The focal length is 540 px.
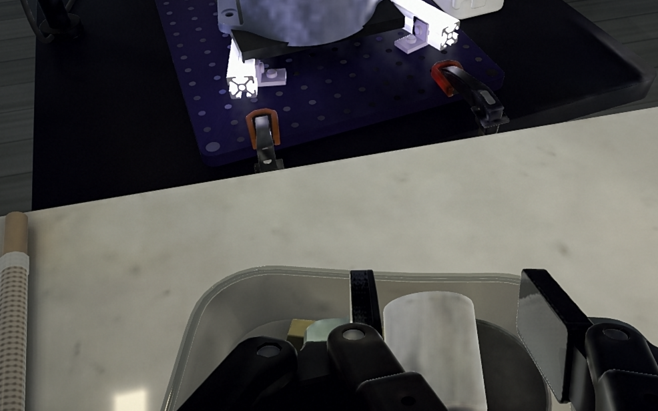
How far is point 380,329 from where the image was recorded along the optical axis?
13.0 centimetres

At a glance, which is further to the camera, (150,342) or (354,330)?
(150,342)

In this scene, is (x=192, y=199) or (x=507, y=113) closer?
(x=192, y=199)

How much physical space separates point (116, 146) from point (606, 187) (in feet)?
1.341

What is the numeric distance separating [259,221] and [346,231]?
0.049 meters

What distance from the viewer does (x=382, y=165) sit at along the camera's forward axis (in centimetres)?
33.0

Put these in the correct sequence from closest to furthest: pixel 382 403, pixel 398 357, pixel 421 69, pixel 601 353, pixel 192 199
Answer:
pixel 382 403 → pixel 601 353 → pixel 398 357 → pixel 192 199 → pixel 421 69

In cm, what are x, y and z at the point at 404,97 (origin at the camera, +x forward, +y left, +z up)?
(51.4, -7.1, 10.3)

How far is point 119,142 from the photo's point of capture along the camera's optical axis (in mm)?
509

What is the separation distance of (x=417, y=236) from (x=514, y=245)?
5.1cm

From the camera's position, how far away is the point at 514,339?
220 mm

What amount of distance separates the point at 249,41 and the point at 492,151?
290 millimetres

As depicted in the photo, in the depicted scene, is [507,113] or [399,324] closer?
[399,324]

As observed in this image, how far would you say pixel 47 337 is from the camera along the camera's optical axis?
25.9 cm

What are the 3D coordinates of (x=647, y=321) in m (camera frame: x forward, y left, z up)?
(0.255, -0.149, -0.055)

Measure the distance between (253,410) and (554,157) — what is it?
0.925 feet

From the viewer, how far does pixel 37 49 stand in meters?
0.625

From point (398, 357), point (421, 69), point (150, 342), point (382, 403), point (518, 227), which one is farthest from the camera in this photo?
point (421, 69)

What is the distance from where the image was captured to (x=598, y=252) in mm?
282

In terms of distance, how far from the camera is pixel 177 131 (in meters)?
0.516

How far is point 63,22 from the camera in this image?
2.065ft

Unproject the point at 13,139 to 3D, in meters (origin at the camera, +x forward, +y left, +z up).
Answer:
(1.764, 1.025, 0.214)

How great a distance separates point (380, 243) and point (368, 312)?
154mm
